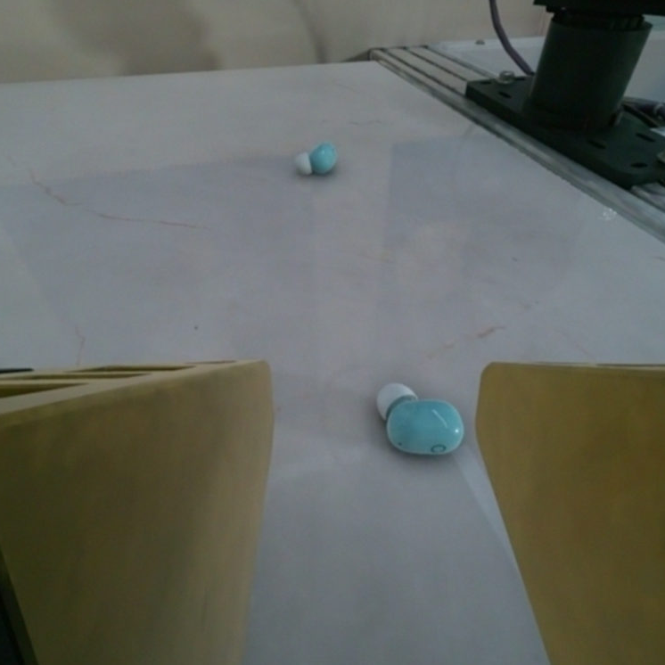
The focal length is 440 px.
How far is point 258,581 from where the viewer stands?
10.4cm

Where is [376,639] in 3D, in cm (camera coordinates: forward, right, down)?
(9.6, 1.0, 6.8)

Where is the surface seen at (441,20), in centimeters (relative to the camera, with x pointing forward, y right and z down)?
(55.4, 13.8, -39.5)

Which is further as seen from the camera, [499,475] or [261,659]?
[261,659]

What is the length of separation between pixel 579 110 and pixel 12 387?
1.219 feet

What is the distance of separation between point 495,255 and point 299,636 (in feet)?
0.572

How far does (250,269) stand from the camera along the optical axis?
0.649 feet

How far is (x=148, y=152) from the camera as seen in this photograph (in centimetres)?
29.7

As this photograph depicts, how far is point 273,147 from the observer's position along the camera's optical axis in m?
0.305

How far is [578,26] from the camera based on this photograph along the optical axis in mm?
283

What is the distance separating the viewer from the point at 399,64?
492 mm

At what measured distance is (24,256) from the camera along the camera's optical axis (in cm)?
20.5

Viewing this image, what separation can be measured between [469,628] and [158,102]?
1.406 feet

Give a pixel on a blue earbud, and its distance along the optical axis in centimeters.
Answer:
[408, 414], 12.2 centimeters

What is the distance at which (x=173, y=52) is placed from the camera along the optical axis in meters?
0.497

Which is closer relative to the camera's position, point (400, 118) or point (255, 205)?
point (255, 205)

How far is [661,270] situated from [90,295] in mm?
253

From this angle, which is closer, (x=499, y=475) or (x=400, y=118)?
(x=499, y=475)
